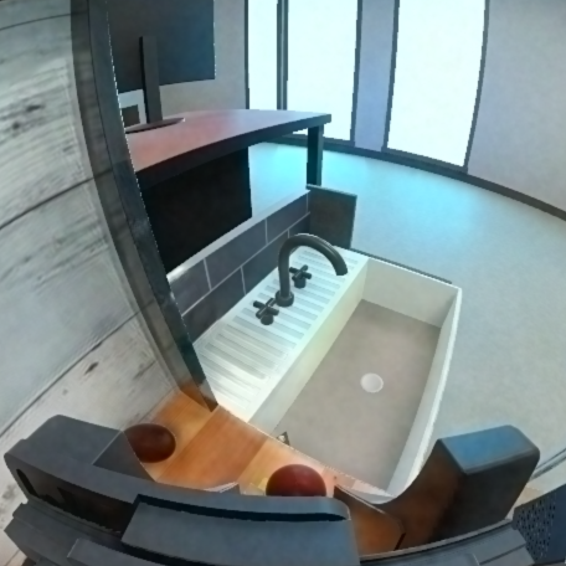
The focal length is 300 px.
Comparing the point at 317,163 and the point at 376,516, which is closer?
the point at 376,516

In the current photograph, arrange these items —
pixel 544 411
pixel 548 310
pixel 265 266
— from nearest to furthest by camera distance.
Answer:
pixel 265 266 → pixel 544 411 → pixel 548 310

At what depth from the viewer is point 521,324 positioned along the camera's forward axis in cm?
103.0

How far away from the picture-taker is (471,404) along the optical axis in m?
0.78

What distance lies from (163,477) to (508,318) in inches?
55.83

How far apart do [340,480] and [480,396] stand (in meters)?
0.87

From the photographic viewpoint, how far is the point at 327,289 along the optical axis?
42.1 cm

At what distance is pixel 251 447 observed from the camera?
0.24m

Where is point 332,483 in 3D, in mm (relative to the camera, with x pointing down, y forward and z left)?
(174, 214, -40)

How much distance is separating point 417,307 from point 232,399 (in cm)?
35.4

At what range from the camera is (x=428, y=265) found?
4.585ft

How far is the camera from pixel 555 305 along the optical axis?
1.10 m

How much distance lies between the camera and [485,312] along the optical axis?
1.11 meters

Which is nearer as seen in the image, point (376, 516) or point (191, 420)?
point (376, 516)

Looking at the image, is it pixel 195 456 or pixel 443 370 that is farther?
pixel 443 370

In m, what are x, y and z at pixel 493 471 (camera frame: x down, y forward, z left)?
(0.031, 0.033, -0.034)

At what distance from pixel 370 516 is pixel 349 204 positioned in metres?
0.44

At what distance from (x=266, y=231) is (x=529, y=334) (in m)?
1.29

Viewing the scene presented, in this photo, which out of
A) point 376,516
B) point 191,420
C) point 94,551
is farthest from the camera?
point 191,420

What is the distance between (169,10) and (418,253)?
5.160ft

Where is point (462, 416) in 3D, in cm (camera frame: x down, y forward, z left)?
(42.3, 74.9, -56.2)

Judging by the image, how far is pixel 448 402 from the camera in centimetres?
79.6

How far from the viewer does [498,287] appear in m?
1.24
